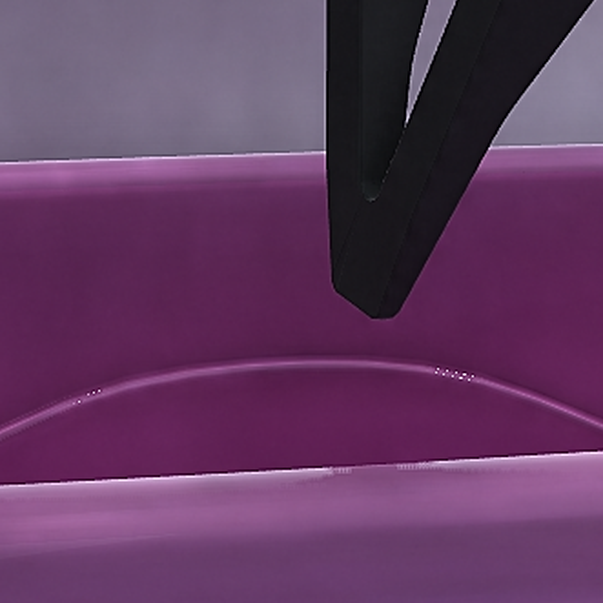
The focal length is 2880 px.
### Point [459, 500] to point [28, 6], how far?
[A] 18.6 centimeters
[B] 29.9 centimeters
B

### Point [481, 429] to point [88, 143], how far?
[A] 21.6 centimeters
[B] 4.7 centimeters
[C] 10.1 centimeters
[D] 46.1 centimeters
C

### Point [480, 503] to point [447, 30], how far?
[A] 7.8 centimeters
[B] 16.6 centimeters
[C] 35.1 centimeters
A

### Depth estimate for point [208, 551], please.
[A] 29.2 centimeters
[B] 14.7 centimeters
A

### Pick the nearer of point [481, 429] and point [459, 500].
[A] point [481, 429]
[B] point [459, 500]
B

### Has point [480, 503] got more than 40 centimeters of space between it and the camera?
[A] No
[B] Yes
A

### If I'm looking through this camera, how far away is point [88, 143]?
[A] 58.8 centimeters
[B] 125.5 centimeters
A

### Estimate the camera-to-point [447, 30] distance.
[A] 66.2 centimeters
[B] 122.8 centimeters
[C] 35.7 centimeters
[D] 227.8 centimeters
C

